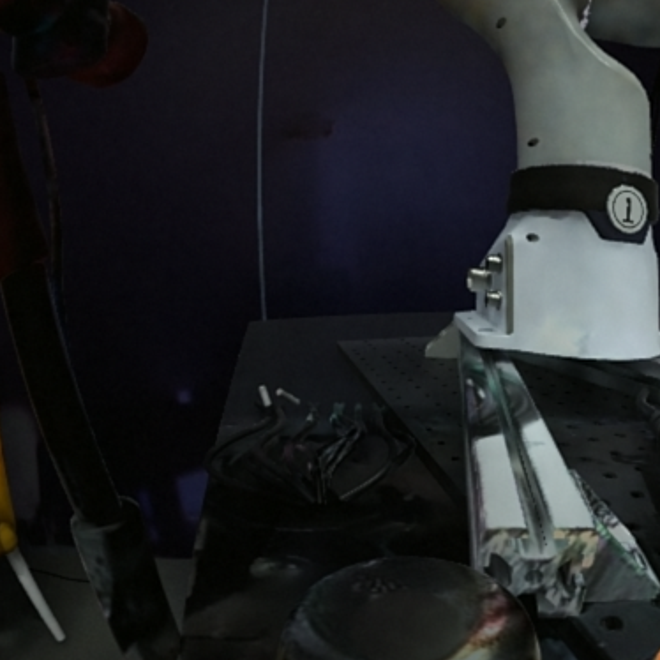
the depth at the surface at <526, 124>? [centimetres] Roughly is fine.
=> 33
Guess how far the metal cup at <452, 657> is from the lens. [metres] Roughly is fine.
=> 0.08
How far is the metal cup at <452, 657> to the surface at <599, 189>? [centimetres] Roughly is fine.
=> 31
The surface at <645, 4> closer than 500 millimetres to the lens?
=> Yes.
